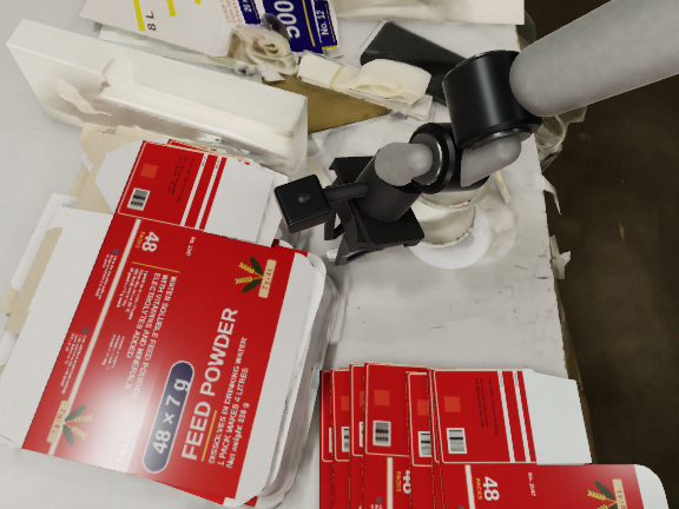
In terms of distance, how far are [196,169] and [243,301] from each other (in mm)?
155

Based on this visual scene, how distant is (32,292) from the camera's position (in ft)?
1.847

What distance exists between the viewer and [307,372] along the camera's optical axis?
2.030 feet

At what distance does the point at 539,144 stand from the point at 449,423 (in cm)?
64.9

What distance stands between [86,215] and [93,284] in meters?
0.077

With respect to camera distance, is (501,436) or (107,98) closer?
(501,436)

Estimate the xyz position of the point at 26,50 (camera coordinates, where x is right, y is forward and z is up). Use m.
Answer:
(-0.332, 0.635, 0.217)

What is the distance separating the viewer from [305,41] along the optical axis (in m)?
0.806

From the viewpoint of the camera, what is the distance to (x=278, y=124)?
24.22 inches

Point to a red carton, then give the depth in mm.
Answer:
[378, 461], 592 mm

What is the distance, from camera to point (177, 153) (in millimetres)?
637

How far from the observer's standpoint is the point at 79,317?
21.81 inches

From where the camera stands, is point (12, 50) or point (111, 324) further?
point (12, 50)

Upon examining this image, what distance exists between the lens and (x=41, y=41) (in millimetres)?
641

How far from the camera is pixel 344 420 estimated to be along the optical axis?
61.2 centimetres

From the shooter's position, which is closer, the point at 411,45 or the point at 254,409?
the point at 254,409

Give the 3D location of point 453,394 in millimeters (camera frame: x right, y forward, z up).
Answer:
(112, 617, -138)

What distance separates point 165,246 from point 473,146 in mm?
304
